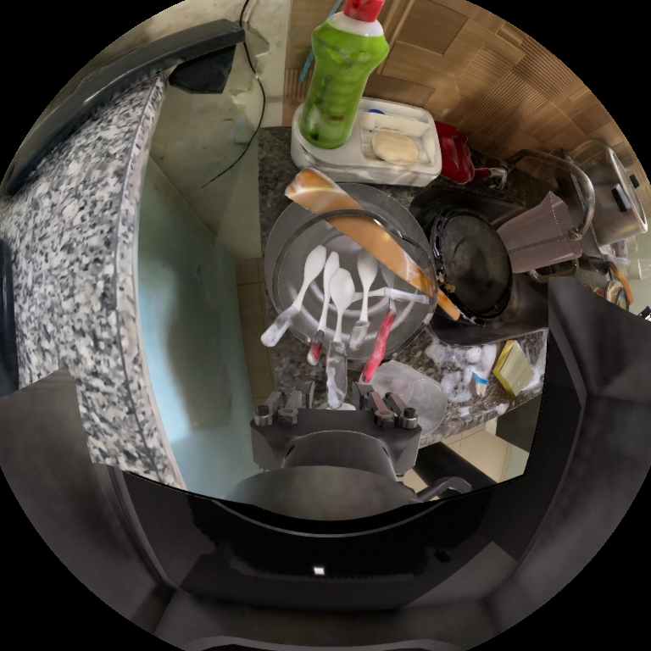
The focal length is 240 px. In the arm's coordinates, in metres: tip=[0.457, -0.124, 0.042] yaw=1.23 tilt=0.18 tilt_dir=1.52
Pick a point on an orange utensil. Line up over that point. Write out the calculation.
Orange utensil: pixel (368, 228)
Spot straight below the gripper: (327, 376)
Error right in the picture ≈ 0.049 m
Error up in the picture ≈ 0.178 m
Picture right, in the arm's axes = (cos(yaw), sin(yaw)) = (cos(1.23), sin(1.23)) = (0.334, 0.942)
Picture up, in the arm's axes = (-sin(yaw), cos(yaw)) = (-0.942, 0.334)
Move = error right × picture right + error up × picture up = 0.049 × (0.334, 0.942) + 0.178 × (-0.942, 0.334) = (-0.151, 0.106) m
New position = tip + move = (0.457, -0.124) + (-0.151, 0.106) = (0.306, -0.018) m
Distance to move = √((-0.151)² + 0.106²) = 0.184 m
Lined up before moving (within 0.02 m)? 0.184 ≥ 0.02, so no
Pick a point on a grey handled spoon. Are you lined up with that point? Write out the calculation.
Grey handled spoon: pixel (337, 371)
Spot straight below the gripper: (327, 376)
Error right in the picture ≈ 0.014 m
Error up in the picture ≈ 0.004 m
Picture right, in the arm's axes = (cos(yaw), sin(yaw)) = (cos(1.23), sin(1.23)) = (0.334, 0.942)
Picture up, in the arm's axes = (-sin(yaw), cos(yaw)) = (-0.942, 0.334)
Move = error right × picture right + error up × picture up = 0.014 × (0.334, 0.942) + 0.004 × (-0.942, 0.334) = (0.001, 0.015) m
New position = tip + move = (0.457, -0.124) + (0.001, 0.015) = (0.458, -0.109) m
Distance to move = √(0.001² + 0.015²) = 0.015 m
Lined up (within 0.02 m)? 0.015 < 0.02, so yes
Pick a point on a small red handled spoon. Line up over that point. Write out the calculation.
Small red handled spoon: pixel (319, 338)
Spot straight below the gripper: (327, 376)
Error right in the picture ≈ -0.008 m
Error up in the picture ≈ 0.042 m
Picture right, in the arm's axes = (cos(yaw), sin(yaw)) = (cos(1.23), sin(1.23)) = (0.334, 0.942)
Picture up, in the arm's axes = (-sin(yaw), cos(yaw)) = (-0.942, 0.334)
Move = error right × picture right + error up × picture up = -0.008 × (0.334, 0.942) + 0.042 × (-0.942, 0.334) = (-0.042, 0.006) m
New position = tip + move = (0.457, -0.124) + (-0.042, 0.006) = (0.415, -0.118) m
Distance to move = √((-0.042)² + 0.006²) = 0.042 m
Lined up before moving (within 0.02 m)? 0.042 ≥ 0.02, so no
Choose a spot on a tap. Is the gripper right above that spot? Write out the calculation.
Tap: pixel (497, 176)
Spot straight below the gripper: (327, 376)
Error right in the picture ≈ 0.295 m
Error up in the picture ≈ 0.321 m
Picture right, in the arm's axes = (cos(yaw), sin(yaw)) = (cos(1.23), sin(1.23)) = (0.334, 0.942)
Picture up, in the arm's axes = (-sin(yaw), cos(yaw)) = (-0.942, 0.334)
Move = error right × picture right + error up × picture up = 0.295 × (0.334, 0.942) + 0.321 × (-0.942, 0.334) = (-0.204, 0.385) m
New position = tip + move = (0.457, -0.124) + (-0.204, 0.385) = (0.253, 0.261) m
Distance to move = √((-0.204)² + 0.385²) = 0.436 m
Lined up (within 0.02 m)? 0.436 ≥ 0.02, so no
